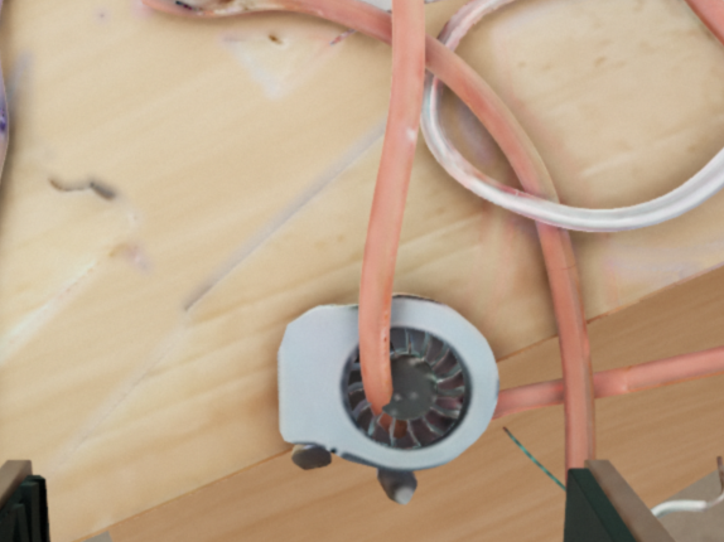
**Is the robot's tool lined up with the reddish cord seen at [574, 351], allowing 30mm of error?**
no

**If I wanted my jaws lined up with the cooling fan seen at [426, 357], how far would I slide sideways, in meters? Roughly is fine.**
That's 0.03m to the right.

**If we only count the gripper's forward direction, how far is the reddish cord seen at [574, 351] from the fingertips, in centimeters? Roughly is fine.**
8cm or so.

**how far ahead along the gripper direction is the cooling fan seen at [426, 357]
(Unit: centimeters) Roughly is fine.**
9cm more.

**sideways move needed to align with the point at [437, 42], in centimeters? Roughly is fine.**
Just about 3cm to the right.

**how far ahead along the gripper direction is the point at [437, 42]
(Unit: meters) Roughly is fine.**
The point at [437, 42]: 0.09m.

